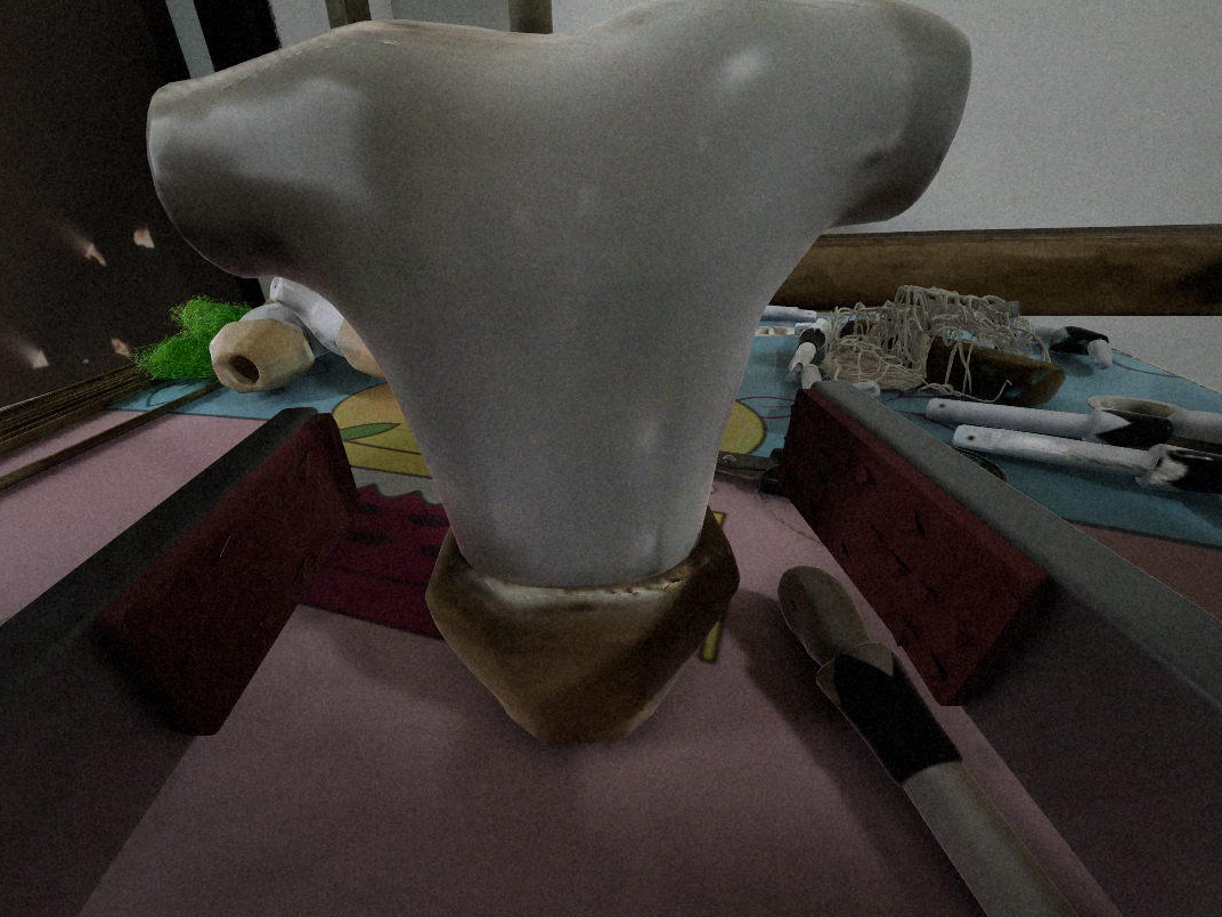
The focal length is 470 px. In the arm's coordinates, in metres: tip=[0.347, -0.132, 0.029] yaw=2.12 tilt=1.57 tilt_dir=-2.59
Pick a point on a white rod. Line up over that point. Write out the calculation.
White rod: pixel (1154, 469)
Where the gripper would land: (579, 672)
Gap right in the picture: about 0.176 m
Gap up in the picture: about 0.055 m
Picture right, in the arm's axes = (cos(yaw), sin(yaw)) = (cos(2.12), sin(2.12)) = (-0.522, 0.853)
Picture up, in the arm's axes = (-sin(yaw), cos(yaw)) = (-0.853, -0.522)
Move = gap right * picture right + gap up * picture up = 0.176 * (-0.522, 0.853) + 0.055 * (-0.853, -0.522) = (-0.139, 0.121) m
New position = tip + move = (0.347, -0.132) + (-0.139, 0.121) = (0.208, -0.011) m
Distance to move = sqrt((-0.139)^2 + 0.121^2) = 0.184 m
Lined up already (within 0.02 m)? 0.184 >= 0.02, so no
